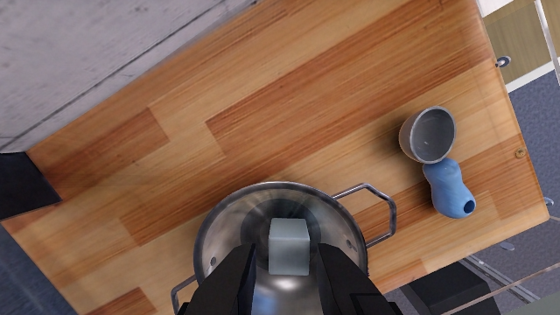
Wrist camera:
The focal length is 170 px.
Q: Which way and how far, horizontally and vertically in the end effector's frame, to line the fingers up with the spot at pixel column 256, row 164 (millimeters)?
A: 21 mm to the left / 44 mm up.
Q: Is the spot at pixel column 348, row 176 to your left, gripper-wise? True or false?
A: False.
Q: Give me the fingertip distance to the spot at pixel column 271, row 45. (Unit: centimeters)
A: Approximately 13.5 cm.
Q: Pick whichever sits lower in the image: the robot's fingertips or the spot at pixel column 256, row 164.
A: The robot's fingertips.
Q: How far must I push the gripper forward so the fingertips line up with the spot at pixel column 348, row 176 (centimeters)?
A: Approximately 3.9 cm.
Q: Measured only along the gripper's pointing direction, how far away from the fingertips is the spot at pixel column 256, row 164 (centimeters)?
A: Approximately 4.0 cm.
